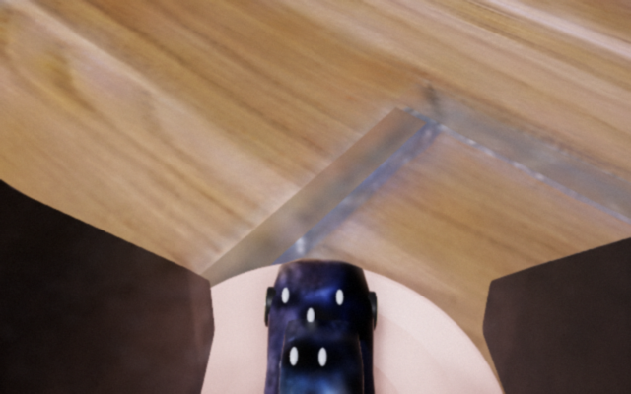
### Teleop here — fingers closer to the point at (304,57) or the point at (437,0)?
the point at (304,57)

### Report the horizontal and vertical correction that brings the gripper in line with the point at (512,4). No need to be exact.
right by 0.10 m, up by 0.01 m

### How far is the point at (512,4) in front of your fingers, counting only the gripper's forward direction? No need to be exact.
0.23 m

